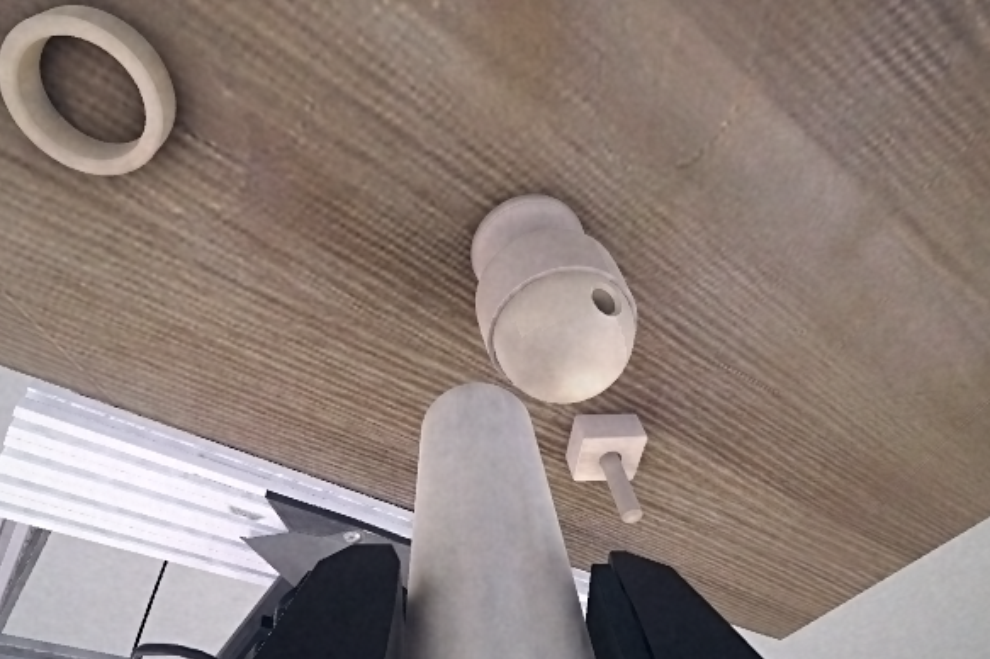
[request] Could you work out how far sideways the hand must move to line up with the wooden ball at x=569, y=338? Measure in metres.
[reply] Close to 0.024 metres to the right.
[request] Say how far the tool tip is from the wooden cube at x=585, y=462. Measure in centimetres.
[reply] 19.1 centimetres in a straight line.
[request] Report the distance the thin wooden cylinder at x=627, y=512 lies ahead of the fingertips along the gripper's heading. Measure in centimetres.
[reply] The thin wooden cylinder at x=627, y=512: 13.7 centimetres.
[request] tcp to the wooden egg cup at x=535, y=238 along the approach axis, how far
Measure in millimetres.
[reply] Around 111 millimetres to go.
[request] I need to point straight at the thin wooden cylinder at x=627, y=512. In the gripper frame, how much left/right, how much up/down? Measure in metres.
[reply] The gripper should go 0.064 metres to the right and 0.077 metres down.
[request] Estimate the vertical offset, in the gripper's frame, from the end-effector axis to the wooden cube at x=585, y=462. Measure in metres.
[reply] The up/down move of the end effector in its own frame that lines it up with the wooden cube at x=585, y=462 is 0.071 metres down.
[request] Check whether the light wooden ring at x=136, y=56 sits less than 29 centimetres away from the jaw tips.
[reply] Yes.
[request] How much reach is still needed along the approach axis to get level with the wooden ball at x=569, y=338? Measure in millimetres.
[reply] 81 millimetres.
